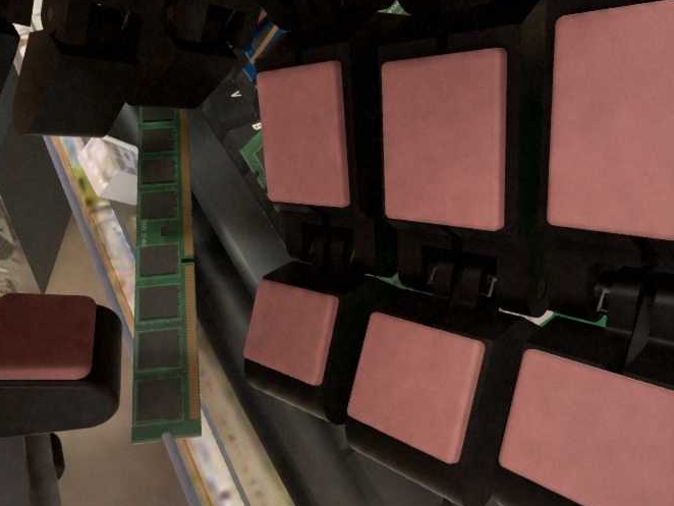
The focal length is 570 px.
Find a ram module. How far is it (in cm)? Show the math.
Pixel: (173, 326)
Edges: (135, 275), (194, 275)
Apparent span = 194 - 135 = 59 px
Actual span ≈ 1.8 cm
Distance = focal length * actual span / apparent span = 570 * 1.8 / 59 = 17.4 cm
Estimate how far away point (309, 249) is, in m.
0.140
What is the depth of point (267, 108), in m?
0.127
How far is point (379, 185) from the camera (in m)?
0.121
